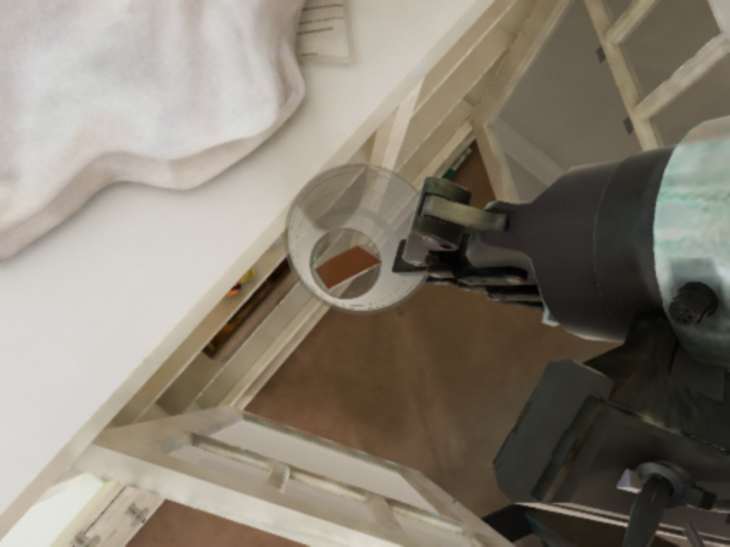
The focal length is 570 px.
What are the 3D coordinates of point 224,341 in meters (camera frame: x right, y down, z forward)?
(-0.234, 0.113, 0.950)

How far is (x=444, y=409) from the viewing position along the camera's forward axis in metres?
1.491

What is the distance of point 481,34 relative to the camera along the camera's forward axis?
3.004ft

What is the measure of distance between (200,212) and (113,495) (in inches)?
19.78

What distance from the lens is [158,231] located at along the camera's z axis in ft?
1.381

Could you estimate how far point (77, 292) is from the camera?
1.336ft

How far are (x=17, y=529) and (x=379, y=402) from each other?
99.7 cm

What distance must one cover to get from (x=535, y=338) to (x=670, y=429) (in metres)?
1.434

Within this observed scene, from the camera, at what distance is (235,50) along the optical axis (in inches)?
14.82

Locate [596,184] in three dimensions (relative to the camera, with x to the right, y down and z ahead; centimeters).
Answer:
(8.6, -3.3, 21.0)

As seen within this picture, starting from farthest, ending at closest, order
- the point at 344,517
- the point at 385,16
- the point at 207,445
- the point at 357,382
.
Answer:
the point at 357,382, the point at 207,445, the point at 344,517, the point at 385,16

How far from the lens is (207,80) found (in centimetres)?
37.5

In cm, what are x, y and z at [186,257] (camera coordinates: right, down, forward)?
(-13.2, -1.2, 41.9)

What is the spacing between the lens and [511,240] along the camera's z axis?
0.234 m

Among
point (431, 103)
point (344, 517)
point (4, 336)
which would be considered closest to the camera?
point (4, 336)

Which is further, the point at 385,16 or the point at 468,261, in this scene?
the point at 385,16

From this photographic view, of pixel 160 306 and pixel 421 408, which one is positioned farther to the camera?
pixel 421 408

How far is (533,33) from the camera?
1.106 m

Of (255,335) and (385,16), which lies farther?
(255,335)

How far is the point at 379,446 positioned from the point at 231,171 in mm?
1157

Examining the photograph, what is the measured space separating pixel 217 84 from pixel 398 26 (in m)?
0.178

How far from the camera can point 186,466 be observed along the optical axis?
1.704ft

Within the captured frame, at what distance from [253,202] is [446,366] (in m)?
1.162
